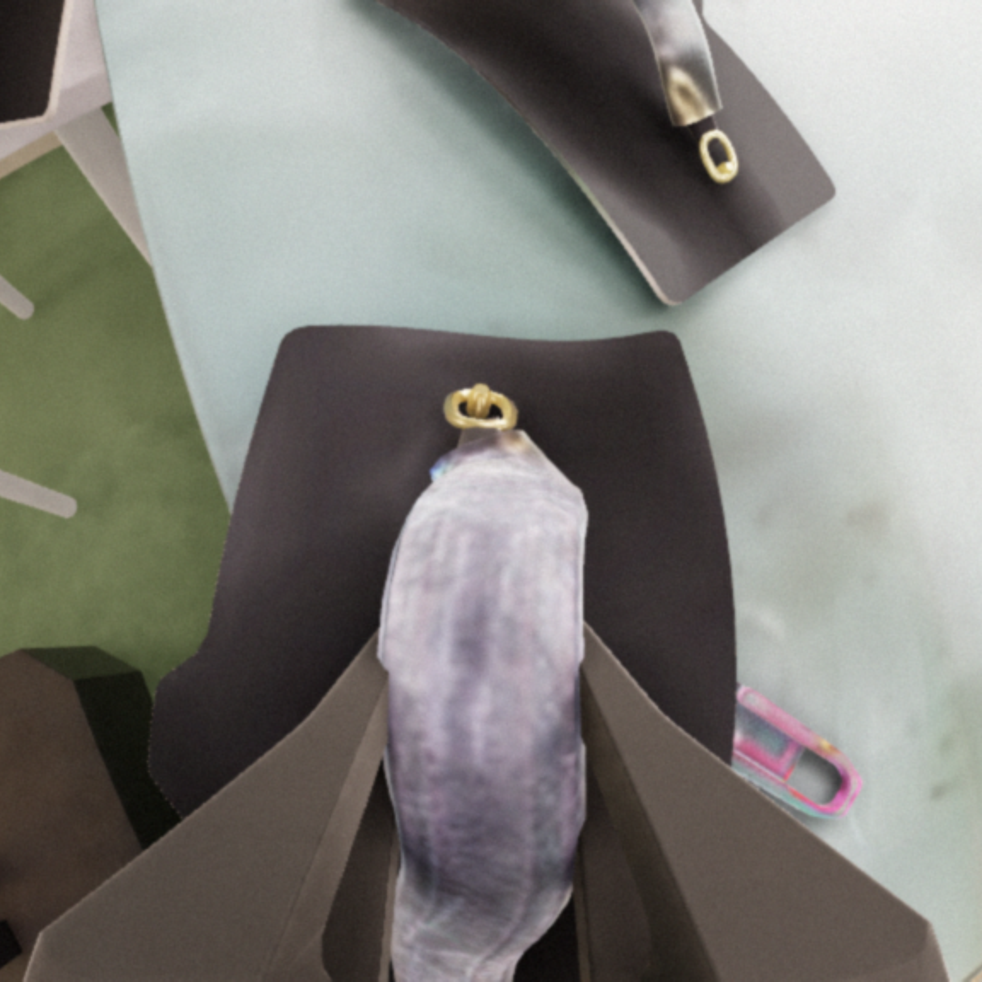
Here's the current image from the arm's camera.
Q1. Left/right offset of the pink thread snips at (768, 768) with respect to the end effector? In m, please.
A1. right: 0.107

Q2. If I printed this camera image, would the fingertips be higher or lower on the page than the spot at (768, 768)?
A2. higher

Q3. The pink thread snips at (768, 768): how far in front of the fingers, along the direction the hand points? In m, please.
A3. 0.049

